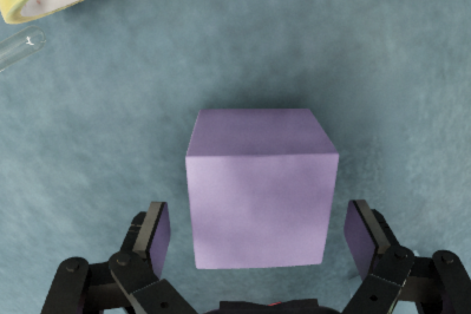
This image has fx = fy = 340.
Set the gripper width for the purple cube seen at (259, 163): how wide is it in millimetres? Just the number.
69
